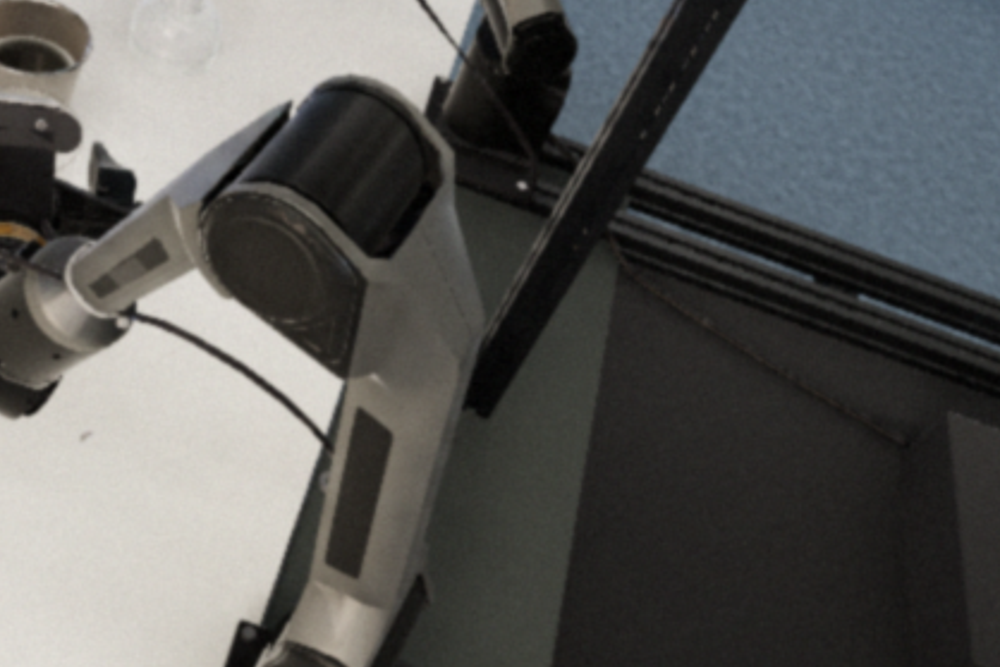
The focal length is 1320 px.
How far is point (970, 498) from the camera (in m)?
1.016
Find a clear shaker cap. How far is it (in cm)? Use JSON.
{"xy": [161, 44], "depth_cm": 115.4}
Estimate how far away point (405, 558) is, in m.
0.617
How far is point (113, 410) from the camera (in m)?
0.940
